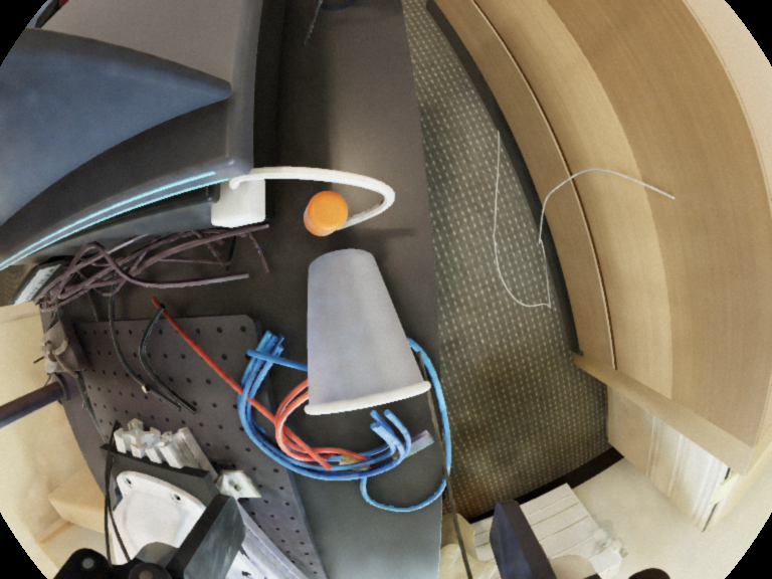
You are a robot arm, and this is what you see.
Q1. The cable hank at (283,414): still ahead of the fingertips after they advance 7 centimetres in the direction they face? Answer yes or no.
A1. Yes.

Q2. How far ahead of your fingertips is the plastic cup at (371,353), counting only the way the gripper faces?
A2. Looks like 8.7 centimetres.

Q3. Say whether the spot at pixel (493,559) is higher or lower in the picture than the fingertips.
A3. The spot at pixel (493,559) is lower in the picture.

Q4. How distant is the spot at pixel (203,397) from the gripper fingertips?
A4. Looks like 24.1 centimetres.

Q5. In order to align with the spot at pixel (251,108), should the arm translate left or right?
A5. Pretty sure it's left.

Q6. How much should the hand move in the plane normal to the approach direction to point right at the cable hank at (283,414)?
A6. You'd move 7.6 centimetres to the left and 3.7 centimetres down.

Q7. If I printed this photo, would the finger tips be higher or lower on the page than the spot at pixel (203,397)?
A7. In the photo, the finger tips appear lower than the spot at pixel (203,397).

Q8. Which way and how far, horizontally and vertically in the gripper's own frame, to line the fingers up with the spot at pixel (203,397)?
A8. In gripper coordinates, pointing the fingers straight at the spot at pixel (203,397) calls for a shift of 17.4 centimetres to the left and 4.5 centimetres down.

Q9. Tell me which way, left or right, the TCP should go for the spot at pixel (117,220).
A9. Confirmed: left.

